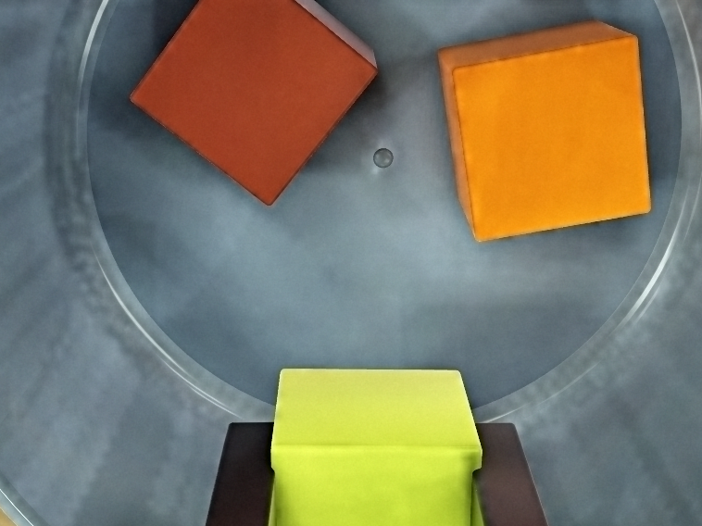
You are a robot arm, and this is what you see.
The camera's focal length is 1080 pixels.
Compute the lateral displacement of the red block at (207, 91) from the center of the fingertips. Measure in metres. Format: JSON Count right as positive.
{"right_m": -0.02}

how much distance between gripper fingers and the orange block at (510, 114)
Measure in metres. Format: JSON
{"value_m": 0.06}

Tool tip moves 0.06 metres along its heading. Still short of the red block at (207, 91) afterwards? Format: JSON
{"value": false}

how far up or down should you move the gripper, in its own frame, to line up on the red block at (207, 91) (metres)? Format: JSON Use signs: + is up.
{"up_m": 0.05}

